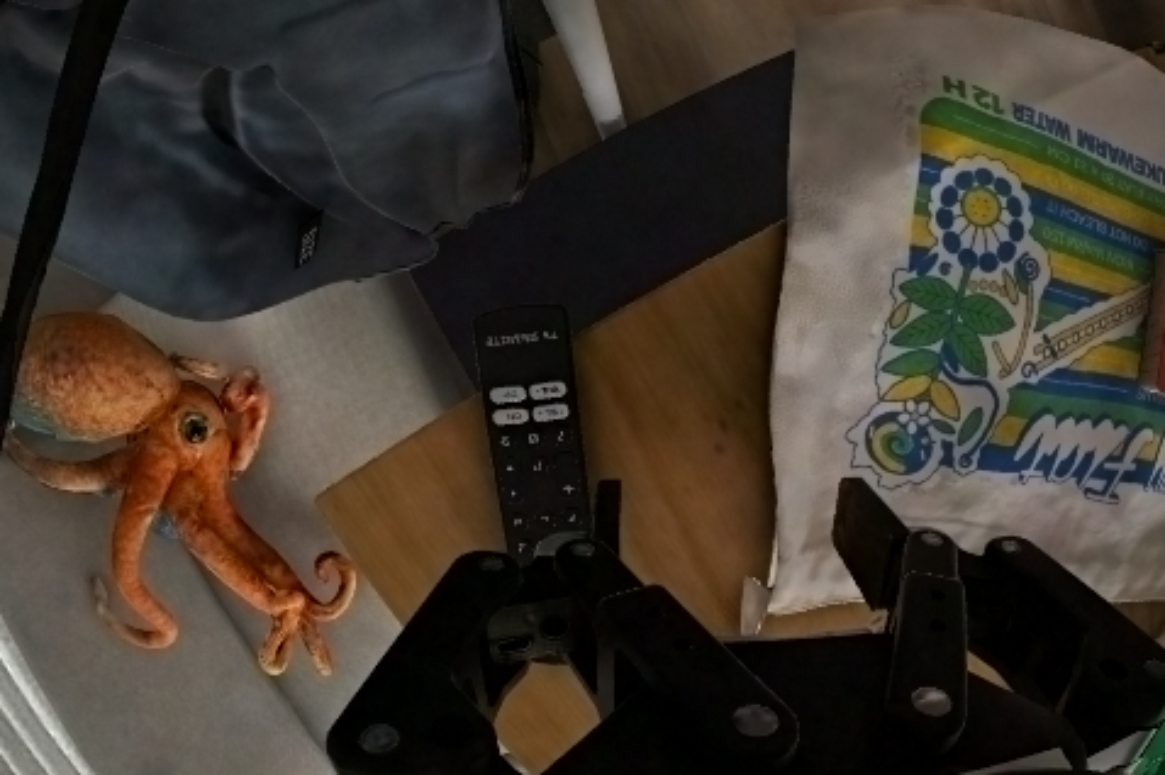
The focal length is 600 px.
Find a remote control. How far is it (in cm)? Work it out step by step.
Position in the image: (525, 352)
Opposite edges: (487, 439), (581, 428)
Apparent size = √((581 - 487)² + (439 - 428)²) = 95 px
Actual size ≈ 3.7 cm
Depth = focal length × actual size / apparent size = 600 × 3.7 / 95 = 23.4 cm
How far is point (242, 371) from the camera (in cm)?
71.1
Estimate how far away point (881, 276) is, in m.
0.22
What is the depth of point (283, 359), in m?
0.77
